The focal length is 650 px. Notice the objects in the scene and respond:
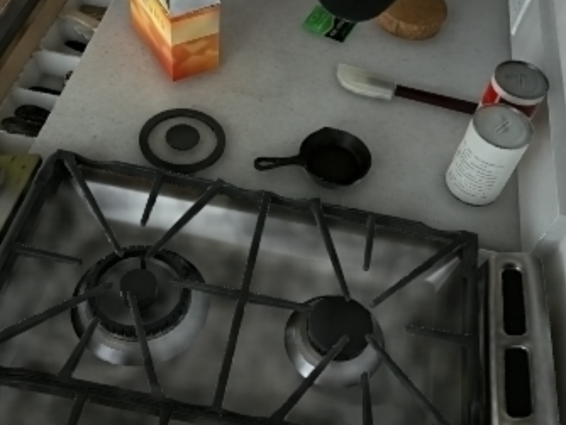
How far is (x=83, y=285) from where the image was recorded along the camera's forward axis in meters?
0.736

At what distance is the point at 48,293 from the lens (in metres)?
0.740

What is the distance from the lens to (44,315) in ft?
2.106

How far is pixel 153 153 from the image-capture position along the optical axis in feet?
2.729

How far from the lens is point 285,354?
72.7cm

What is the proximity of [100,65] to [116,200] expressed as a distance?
9.39 inches

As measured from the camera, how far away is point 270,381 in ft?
2.317

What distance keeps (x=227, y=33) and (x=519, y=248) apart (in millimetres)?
529

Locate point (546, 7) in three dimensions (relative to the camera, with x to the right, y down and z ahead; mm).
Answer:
(383, -298, 950)

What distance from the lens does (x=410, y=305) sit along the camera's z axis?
30.80 inches

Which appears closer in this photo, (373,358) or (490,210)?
(373,358)

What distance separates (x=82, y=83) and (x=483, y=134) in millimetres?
536

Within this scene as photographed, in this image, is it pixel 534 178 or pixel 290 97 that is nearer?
pixel 534 178

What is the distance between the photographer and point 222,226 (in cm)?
79.7

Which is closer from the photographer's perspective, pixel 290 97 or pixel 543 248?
pixel 543 248

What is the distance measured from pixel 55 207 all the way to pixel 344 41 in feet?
1.670

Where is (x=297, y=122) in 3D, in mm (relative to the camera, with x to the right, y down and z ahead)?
(20, -123, 900)
